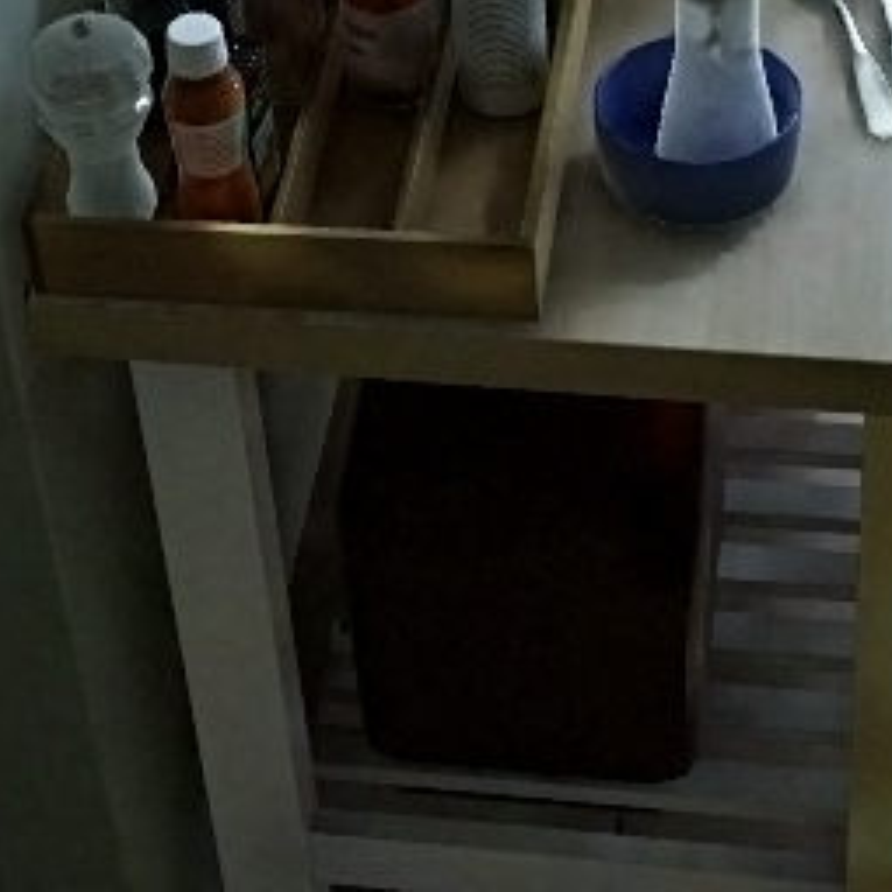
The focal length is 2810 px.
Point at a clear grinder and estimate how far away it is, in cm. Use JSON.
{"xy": [89, 96], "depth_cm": 138.6}
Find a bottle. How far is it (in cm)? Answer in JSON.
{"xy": [215, 162], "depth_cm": 140.3}
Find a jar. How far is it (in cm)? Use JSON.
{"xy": [397, 61], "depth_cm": 151.7}
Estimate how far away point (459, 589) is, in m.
1.749
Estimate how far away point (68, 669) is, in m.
1.623
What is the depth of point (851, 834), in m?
1.724
